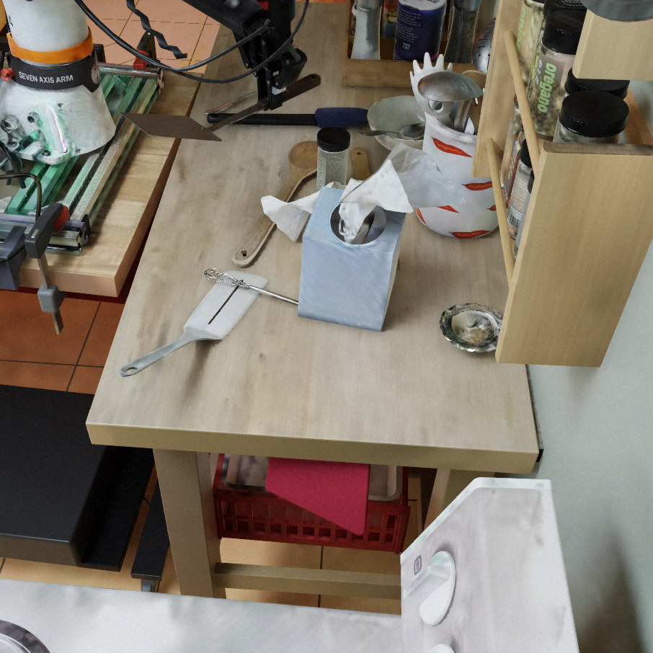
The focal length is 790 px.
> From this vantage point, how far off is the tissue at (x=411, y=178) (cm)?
94.3 cm
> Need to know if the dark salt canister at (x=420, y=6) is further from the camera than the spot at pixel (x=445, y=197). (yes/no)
Yes
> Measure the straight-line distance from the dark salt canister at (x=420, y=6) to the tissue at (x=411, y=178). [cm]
62.1 cm
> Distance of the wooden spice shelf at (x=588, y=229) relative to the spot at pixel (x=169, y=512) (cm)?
81.7 cm
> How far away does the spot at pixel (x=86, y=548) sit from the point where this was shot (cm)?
168.2 cm
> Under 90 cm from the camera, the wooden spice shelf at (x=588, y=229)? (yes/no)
Yes
